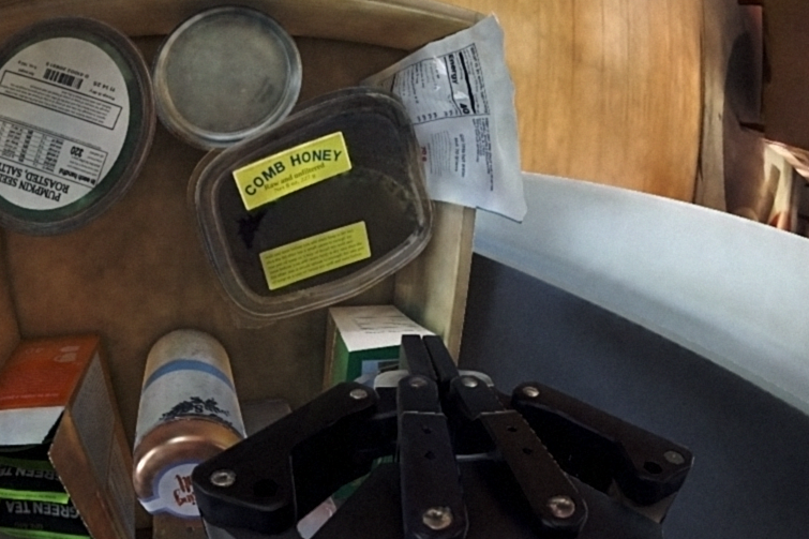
Query: Is the TCP nearer the clear container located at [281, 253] or the white packet located at [445, 74]?
Result: clear container
Query: What's the left-right and up-down distance between where the gripper is pointing and the small can located at [194, 386]? Answer in meters.
Result: 0.116 to the left, 0.041 down
Query: Quick one: fingertip distance to pixel [75, 251]? Answer in meters. Digits only.
Result: 0.246
Query: What translation, sideways and vertical only, points the jaws at pixel [31, 369]? Answer in meters.
Result: 0.234 to the left, 0.031 down
Query: What's the fingertip-to-target distance if the target is pixel [466, 309]? Answer in meters. Digits only.
Result: 0.164
Query: How far in front of the end effector tip, along its axis, is the small can located at [194, 386]? Answer in meters. Digits only.
Result: 0.047
Query: Pixel [31, 369]: still ahead of the fingertips after they advance 0.021 metres in the direction they face? True or false?
Result: True
